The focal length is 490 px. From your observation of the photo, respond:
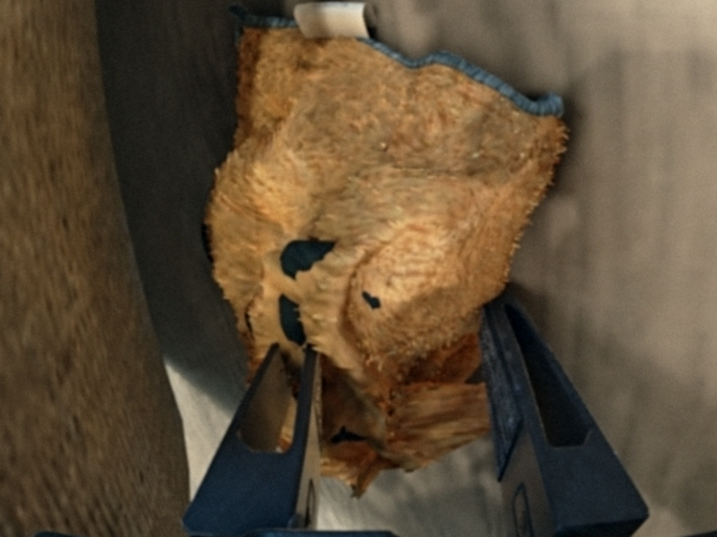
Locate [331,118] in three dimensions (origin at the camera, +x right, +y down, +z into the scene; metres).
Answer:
(-0.007, -0.035, 0.113)

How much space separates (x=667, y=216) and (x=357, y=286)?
0.068m

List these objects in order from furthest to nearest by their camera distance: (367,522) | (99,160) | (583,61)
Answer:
1. (367,522)
2. (99,160)
3. (583,61)

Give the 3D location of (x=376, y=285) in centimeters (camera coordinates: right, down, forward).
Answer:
(0.3, 0.3, 9.3)

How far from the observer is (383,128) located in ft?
0.356

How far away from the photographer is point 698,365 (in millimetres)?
97

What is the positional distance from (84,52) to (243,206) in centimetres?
9.6

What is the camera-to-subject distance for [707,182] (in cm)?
8.2

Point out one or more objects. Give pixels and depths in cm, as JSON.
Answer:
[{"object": "orange cloth", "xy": [342, 163], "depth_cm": 10.6}]

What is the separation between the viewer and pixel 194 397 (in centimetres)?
40.6

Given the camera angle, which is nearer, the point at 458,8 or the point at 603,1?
the point at 603,1

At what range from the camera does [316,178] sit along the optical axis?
109 mm

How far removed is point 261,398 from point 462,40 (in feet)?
0.302

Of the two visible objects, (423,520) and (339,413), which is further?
(423,520)

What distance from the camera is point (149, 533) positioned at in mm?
164

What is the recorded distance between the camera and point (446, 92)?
0.104m

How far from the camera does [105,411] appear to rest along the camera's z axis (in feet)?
0.472

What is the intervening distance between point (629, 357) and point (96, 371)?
15.6 centimetres
